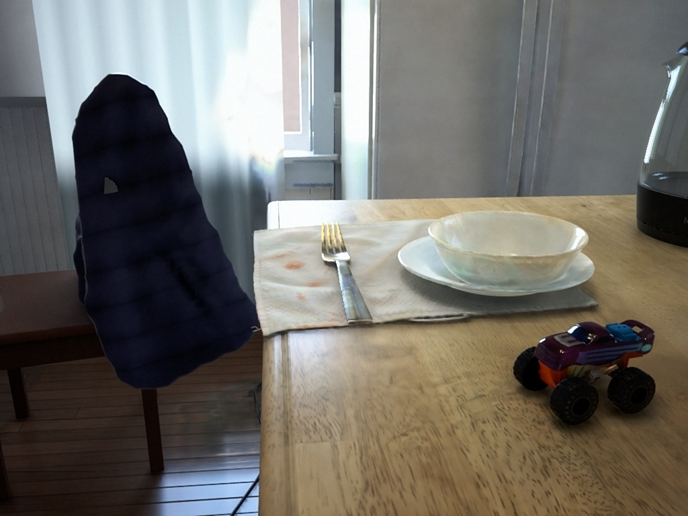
closest to cam between the toy monster truck at 581,357 and the surface at 680,336?
toy monster truck at 581,357
From the camera's point of view, is the silver fork at 355,297 or the white bowl at 455,238 farther away?
white bowl
I'd like to know how much farther the surface at 458,179 is than the surface at 571,302 from where the camera is. Report lengths in m. Number only.
1.213
How much further away from here is the surface at 540,158 than the surface at 634,486? Report lengths in m. Number only.
1.377
In three-dimensional space, how far apart are the surface at 540,158 and the toy monster truck at 581,357? Report lengths in m. Number only.
1.419
need distance the white bowl at 455,238 to the silver fork at 355,297
Report lengths in m. Number only.
0.138
Of the surface at 559,406 and the surface at 319,509, which one is farther from the camera?
surface at 559,406
What is the direct line distance between the surface at 680,336 and the surface at 634,486? Report lengths in m. Number only.
0.202
